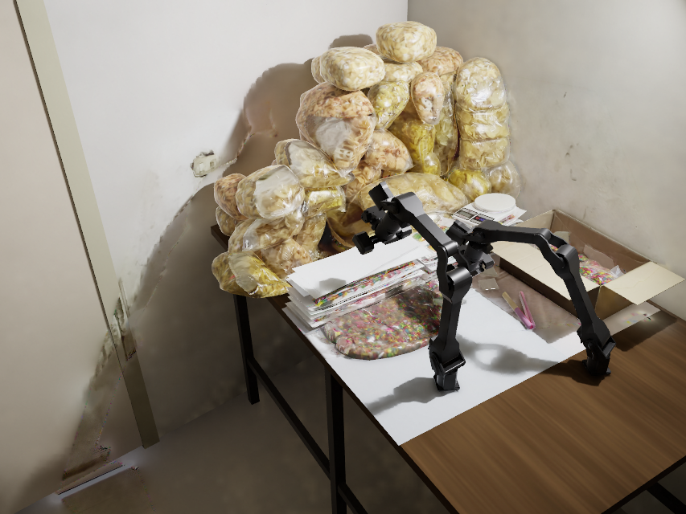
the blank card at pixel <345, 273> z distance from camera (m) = 2.07
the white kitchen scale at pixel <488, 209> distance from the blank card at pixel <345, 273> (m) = 0.64
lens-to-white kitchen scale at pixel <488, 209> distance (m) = 2.35
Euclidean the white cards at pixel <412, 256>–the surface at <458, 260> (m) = 0.50
